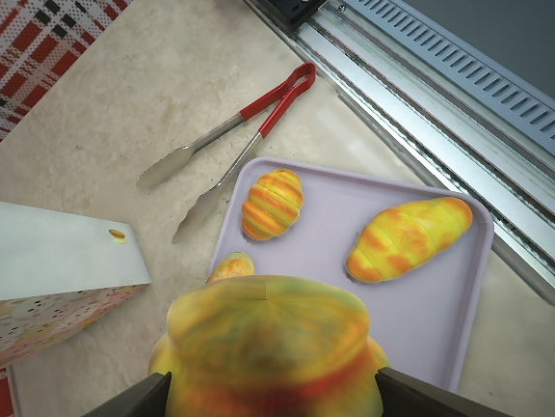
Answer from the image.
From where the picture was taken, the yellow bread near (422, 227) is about 248 millimeters away.
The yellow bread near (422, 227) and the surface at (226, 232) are 213 millimeters apart.
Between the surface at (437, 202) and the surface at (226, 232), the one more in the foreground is the surface at (437, 202).
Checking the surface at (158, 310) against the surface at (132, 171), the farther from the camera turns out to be the surface at (132, 171).
